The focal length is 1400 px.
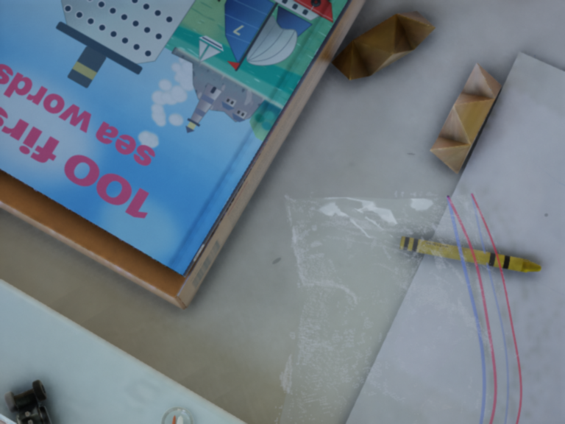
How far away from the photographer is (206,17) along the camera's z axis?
0.826m

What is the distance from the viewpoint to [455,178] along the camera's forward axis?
86.6cm

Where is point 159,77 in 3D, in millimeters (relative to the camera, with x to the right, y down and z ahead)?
(-72, -79, 819)

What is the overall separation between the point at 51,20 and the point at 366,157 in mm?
210

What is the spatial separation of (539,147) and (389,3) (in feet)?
0.434

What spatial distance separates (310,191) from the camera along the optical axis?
868 millimetres

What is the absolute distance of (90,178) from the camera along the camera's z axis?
31.83 inches

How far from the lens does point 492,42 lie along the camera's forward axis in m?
0.883

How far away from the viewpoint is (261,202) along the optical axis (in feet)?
2.844

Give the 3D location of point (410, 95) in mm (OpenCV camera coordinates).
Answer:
(80, -73, 878)

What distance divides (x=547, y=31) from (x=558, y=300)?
0.172m

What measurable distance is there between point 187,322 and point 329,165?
13.1 cm

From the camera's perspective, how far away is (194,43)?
823 millimetres

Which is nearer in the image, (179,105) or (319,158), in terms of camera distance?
(179,105)

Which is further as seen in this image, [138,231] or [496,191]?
[496,191]

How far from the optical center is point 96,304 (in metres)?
0.858
